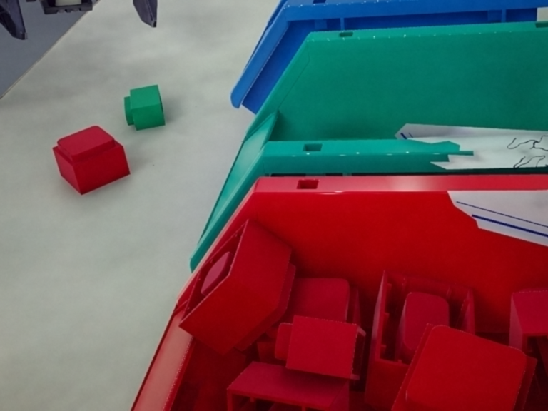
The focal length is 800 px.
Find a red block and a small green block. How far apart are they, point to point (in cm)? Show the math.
Red block: pixel (224, 320), depth: about 26.1 cm
Small green block: pixel (151, 113), depth: about 50.2 cm
Offset in the image plane: about 11.3 cm
Depth offset = 50.2 - 26.1 = 24.1 cm
Distance = sqrt(offset in the image plane^2 + depth offset^2) = sqrt(11.3^2 + 24.1^2) = 26.6 cm
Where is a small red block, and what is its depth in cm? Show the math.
Pixel: (306, 333)
Edge pixels: (315, 373), (323, 319)
Size in the image = sqrt((323 - 315)^2 + (373 - 319)^2) = 55 px
True size: about 1.5 cm
Depth = focal length * true size / size in the image = 800 * 1.5 / 55 = 21.8 cm
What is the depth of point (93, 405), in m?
0.31
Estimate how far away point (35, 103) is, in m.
0.56
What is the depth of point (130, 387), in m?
0.32
